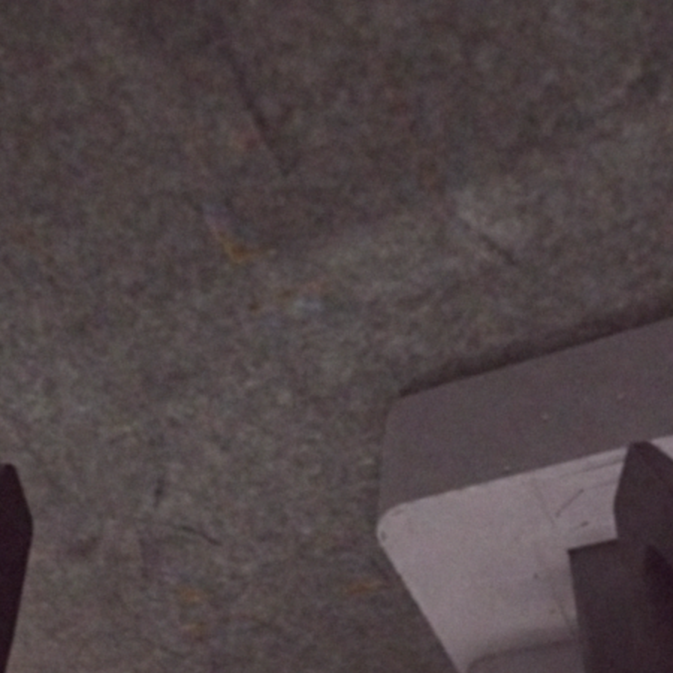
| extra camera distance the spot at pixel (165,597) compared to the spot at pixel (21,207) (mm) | 396 |
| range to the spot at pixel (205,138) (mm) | 987 |
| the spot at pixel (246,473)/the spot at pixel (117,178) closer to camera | spot at pixel (117,178) |
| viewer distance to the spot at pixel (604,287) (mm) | 1040 |
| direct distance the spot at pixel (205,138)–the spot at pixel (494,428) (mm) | 446 |
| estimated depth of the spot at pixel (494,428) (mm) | 974 |
